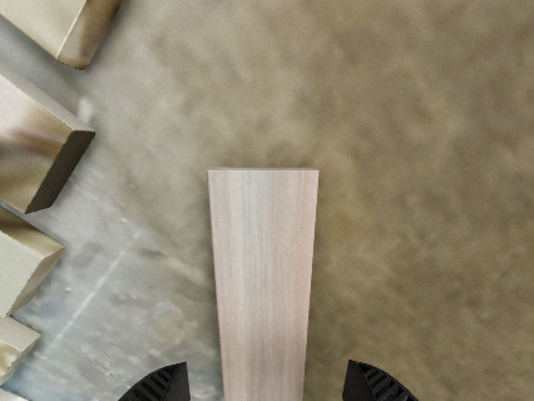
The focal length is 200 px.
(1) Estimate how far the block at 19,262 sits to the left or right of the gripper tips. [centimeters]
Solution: Should be 11.7 cm left.
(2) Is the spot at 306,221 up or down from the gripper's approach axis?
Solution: Shift up.
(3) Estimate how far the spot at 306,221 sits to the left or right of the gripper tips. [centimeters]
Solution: Should be 1.8 cm right.
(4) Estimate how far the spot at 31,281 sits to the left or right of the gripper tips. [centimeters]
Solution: Should be 11.8 cm left.
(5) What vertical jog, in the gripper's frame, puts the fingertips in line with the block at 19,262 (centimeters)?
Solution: Offset is 4.3 cm up.
